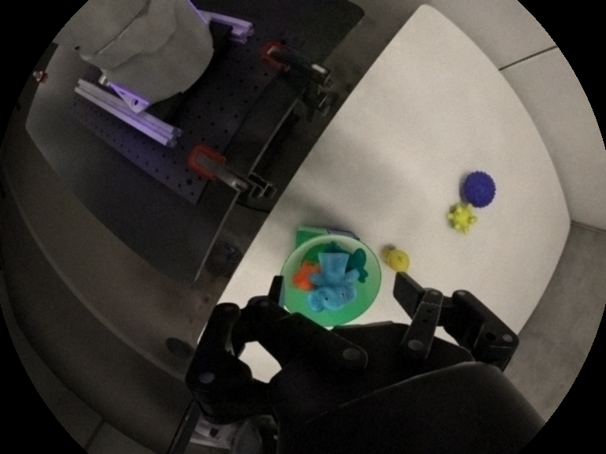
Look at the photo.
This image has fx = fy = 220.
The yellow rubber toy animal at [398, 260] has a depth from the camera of 36.3 centimetres.
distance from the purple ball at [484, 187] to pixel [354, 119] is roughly 31.3 centimetres
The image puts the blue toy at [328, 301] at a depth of 28.7 centimetres.
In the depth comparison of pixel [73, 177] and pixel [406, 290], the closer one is pixel [406, 290].
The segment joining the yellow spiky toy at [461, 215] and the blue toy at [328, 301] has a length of 35.1 centimetres.
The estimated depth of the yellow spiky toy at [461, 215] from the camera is 38.4 centimetres.
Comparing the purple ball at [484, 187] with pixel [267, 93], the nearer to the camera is pixel [267, 93].
